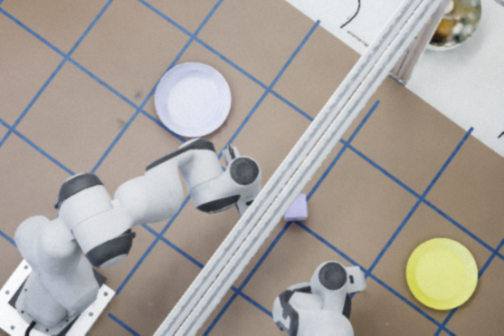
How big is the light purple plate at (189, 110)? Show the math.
Physical size ≈ 20.2 cm
Edges: (154, 99), (230, 99)
Apparent size = 230 - 154 = 76 px
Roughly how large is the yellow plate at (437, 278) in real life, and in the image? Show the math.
Physical size ≈ 18.7 cm
Edges: (442, 238), (442, 309)
Apparent size = 309 - 238 = 71 px
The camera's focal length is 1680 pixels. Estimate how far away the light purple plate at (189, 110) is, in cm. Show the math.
Distance = focal length × physical size / apparent size = 1680 × 20.2 / 76 = 446.5 cm
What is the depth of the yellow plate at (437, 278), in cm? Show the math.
Distance = focal length × physical size / apparent size = 1680 × 18.7 / 71 = 442.5 cm
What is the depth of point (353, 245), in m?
4.426
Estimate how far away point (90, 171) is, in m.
4.460
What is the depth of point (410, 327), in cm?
438.4
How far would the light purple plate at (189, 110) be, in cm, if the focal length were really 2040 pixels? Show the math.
Distance = focal length × physical size / apparent size = 2040 × 20.2 / 76 = 542.2 cm
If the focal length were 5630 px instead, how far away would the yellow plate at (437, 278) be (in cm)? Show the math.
Distance = focal length × physical size / apparent size = 5630 × 18.7 / 71 = 1482.8 cm
